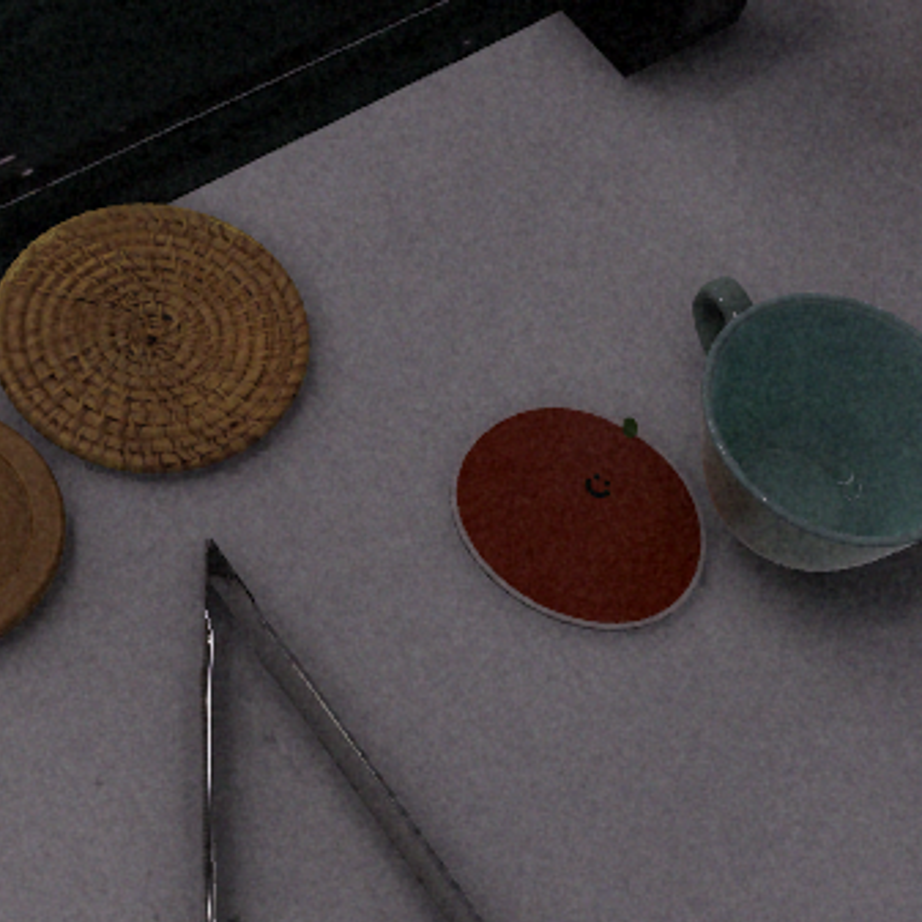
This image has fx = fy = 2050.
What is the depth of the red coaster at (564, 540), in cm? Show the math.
True size ≈ 9.0 cm
Opposite edges: (486, 424), (675, 612)
Size in pixels = sqrt((675 - 486)^2 + (612 - 424)^2) = 267 px
Distance = focal length * true size / size in pixels = 2050 * 9.0 / 267 = 69.1 cm
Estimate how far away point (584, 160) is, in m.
0.765
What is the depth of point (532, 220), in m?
0.748
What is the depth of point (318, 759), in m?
0.637
